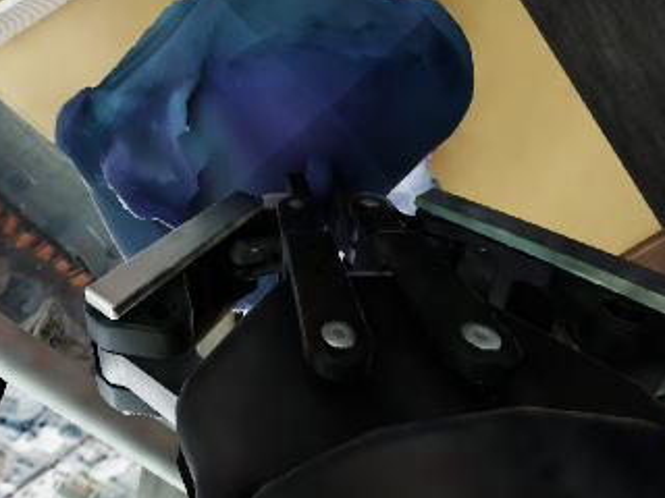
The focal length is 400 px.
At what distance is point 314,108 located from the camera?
0.141m

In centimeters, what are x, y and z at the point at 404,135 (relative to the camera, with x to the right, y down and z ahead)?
(2.4, -4.7, 16.2)

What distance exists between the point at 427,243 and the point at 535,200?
0.499 meters

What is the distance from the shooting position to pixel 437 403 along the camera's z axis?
8.2cm

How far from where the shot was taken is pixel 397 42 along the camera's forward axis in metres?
0.144

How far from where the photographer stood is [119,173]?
0.481 ft

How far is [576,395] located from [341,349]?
0.131ft

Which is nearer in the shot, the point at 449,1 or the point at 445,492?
the point at 445,492

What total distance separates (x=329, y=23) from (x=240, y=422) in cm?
13.0

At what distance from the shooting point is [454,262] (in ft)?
0.477

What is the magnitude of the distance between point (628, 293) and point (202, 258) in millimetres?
92

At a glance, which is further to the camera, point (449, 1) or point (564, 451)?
point (449, 1)

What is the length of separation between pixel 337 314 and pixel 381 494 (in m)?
0.041

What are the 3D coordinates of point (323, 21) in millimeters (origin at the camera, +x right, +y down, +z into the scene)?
(-4, -85, 136)

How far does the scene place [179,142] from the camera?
139 mm

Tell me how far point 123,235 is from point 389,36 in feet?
0.472

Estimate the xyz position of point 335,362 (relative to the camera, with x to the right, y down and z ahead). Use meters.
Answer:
(-0.002, 0.017, 0.076)

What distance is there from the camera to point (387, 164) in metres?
0.163

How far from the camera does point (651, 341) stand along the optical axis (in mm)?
103

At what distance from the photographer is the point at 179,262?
0.091 metres
